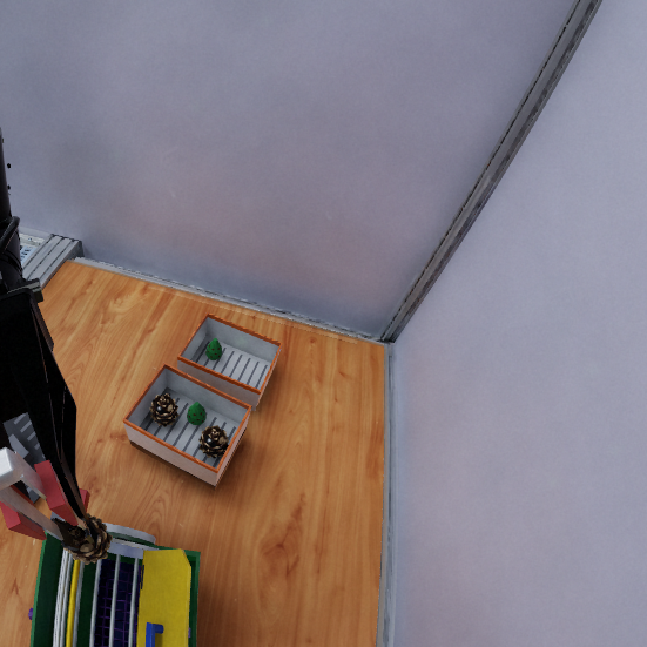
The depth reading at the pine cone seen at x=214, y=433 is 46 cm.
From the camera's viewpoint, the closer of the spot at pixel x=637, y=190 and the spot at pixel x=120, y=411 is the spot at pixel x=637, y=190.
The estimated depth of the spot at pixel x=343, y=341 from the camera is 76 cm.
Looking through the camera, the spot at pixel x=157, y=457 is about 47 cm away.
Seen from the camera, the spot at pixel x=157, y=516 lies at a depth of 44 cm.
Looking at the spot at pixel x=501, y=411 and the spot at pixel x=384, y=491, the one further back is the spot at pixel x=384, y=491.
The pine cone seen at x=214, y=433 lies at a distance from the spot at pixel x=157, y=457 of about 10 cm.
